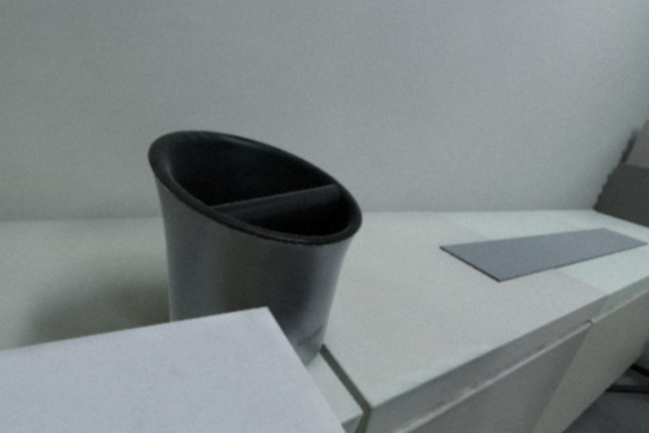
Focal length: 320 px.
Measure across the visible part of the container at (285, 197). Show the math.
Actual span ≈ 16.5 cm
Opposite edges: (148, 152), (361, 223)
Span in the image = √((361 − 148)² + (223 − 152)²) = 225 px
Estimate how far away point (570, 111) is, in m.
1.14
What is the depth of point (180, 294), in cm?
23.7
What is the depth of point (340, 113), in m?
0.64
